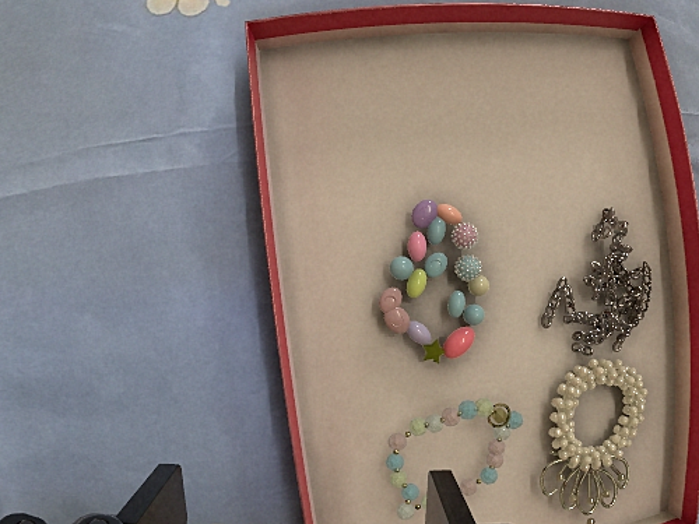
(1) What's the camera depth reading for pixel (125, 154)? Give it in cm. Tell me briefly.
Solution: Depth: 22.9cm.
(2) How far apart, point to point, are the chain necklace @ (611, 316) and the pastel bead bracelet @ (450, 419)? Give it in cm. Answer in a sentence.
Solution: I'd say 9.7cm.
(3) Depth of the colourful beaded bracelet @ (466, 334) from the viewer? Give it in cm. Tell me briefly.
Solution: Roughly 21.8cm.
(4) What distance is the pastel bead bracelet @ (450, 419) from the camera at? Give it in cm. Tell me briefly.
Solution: 20.7cm.
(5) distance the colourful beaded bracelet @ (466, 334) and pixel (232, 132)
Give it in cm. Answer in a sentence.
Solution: It comes to 14.5cm.
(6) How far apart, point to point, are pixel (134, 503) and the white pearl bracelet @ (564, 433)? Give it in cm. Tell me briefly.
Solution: roughly 19.6cm
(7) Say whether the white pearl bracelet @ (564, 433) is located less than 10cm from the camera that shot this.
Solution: No.
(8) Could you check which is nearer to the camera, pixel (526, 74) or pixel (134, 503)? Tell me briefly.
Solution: Pixel (134, 503), it seems.
